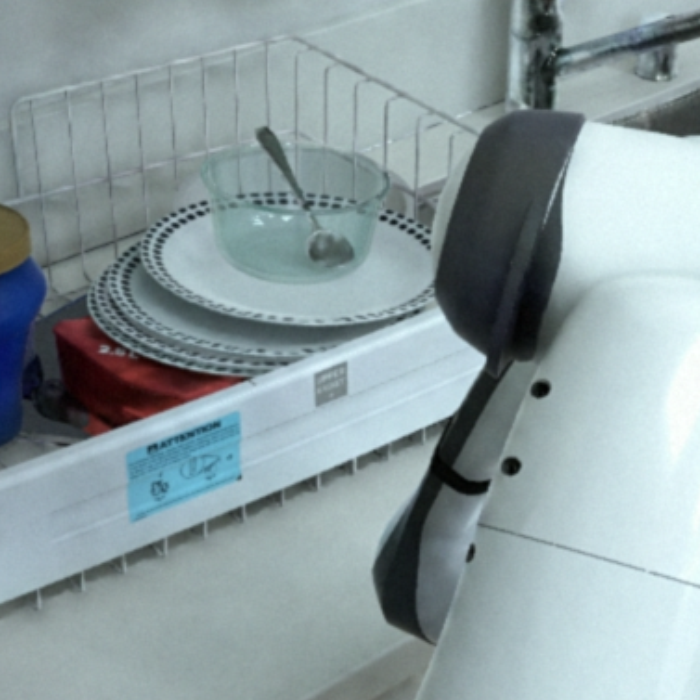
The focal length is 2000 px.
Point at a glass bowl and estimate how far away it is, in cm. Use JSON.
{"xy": [262, 247], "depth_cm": 163.9}
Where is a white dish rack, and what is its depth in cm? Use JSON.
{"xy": [93, 505], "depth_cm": 140.0}
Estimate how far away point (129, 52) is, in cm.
183.8
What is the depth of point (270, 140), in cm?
173.6
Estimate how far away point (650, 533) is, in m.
0.671
